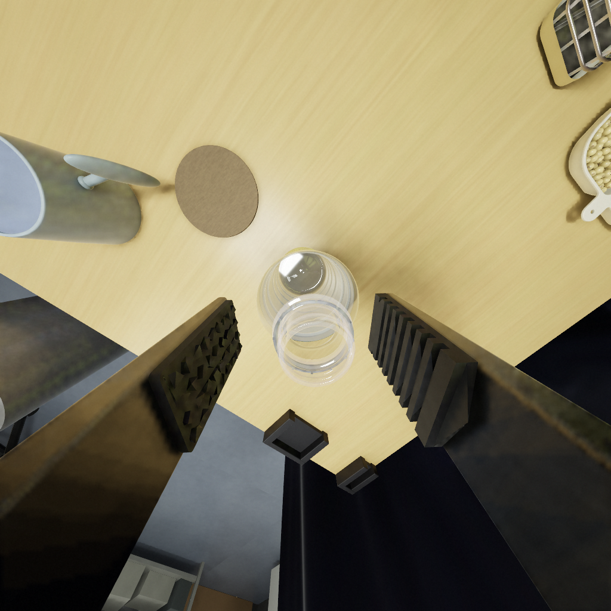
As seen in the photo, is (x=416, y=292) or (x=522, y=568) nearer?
(x=416, y=292)

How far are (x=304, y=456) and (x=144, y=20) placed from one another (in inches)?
24.58

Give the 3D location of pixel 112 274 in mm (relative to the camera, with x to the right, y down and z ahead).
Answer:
(-272, -44, 260)

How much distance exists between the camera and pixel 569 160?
23.3 centimetres

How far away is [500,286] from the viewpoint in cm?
28.6

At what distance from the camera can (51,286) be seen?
0.26 meters

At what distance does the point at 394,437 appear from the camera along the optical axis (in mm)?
378

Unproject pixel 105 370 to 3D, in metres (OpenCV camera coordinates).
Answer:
(-1.257, 0.408, 1.161)

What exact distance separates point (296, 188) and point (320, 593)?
1285 mm

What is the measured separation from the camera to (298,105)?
211mm

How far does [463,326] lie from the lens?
1.001 feet

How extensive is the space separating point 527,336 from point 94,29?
0.69 meters

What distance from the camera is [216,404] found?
4.178ft

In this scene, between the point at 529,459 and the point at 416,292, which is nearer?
the point at 529,459

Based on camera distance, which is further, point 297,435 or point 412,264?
point 297,435

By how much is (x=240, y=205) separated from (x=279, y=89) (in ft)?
0.42

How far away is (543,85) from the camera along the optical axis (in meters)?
0.21
